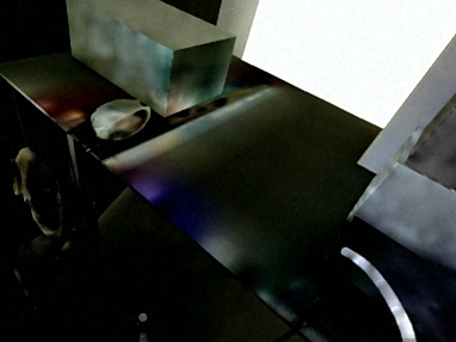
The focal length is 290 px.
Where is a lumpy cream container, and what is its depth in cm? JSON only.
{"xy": [39, 194], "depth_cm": 73.6}
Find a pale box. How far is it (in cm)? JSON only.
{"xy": [130, 40], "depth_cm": 67.0}
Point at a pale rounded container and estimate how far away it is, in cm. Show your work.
Location: (114, 118)
Endpoints: (90, 119), (149, 119)
Size in the image = 149 − 90 = 59 px
Real size ≈ 12.4 cm
Depth = focal length × real size ÷ size in the image = 290 × 12.4 ÷ 59 = 60.9 cm
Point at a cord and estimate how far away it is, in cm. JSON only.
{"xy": [381, 285], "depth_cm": 38.9}
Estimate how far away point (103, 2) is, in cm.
74.5
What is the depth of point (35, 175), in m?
0.72
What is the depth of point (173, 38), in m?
0.65
